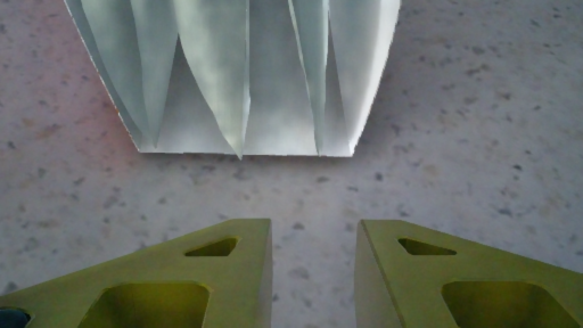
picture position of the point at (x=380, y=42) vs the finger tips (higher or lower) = higher
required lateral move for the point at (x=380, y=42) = right
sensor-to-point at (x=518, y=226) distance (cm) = 16.8
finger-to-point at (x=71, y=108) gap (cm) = 10.3
